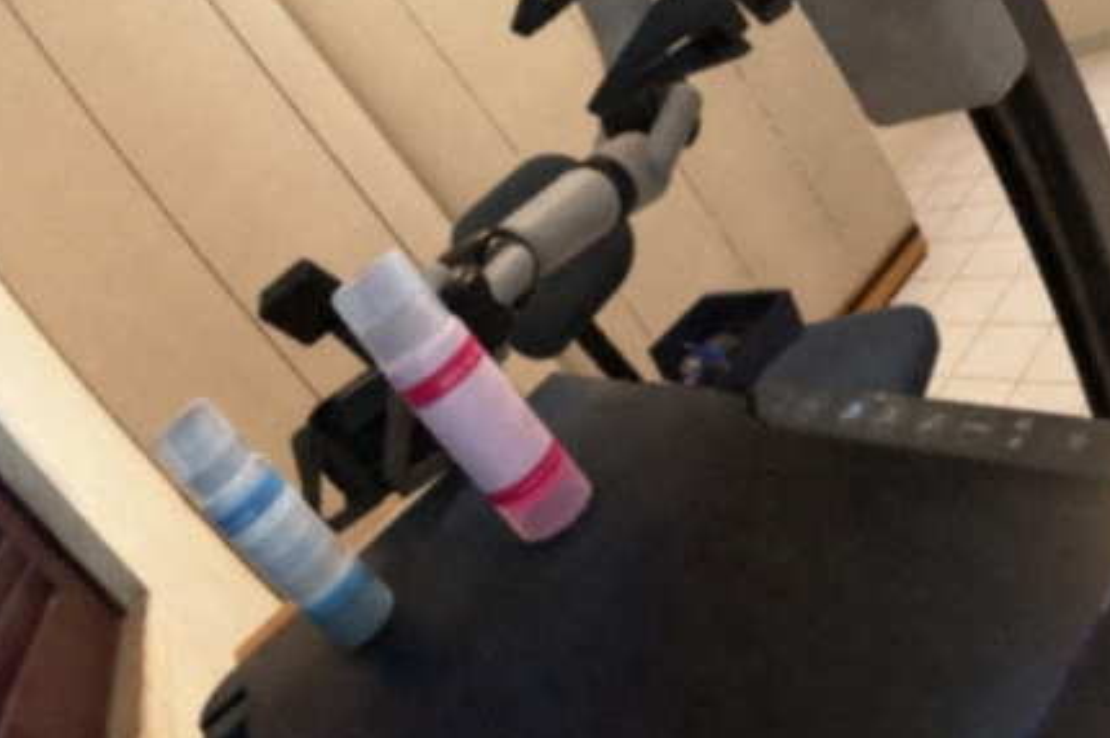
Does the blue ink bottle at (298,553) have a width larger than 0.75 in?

Yes

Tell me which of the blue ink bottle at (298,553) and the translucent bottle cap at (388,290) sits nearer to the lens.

translucent bottle cap

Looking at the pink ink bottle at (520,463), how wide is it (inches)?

1.5

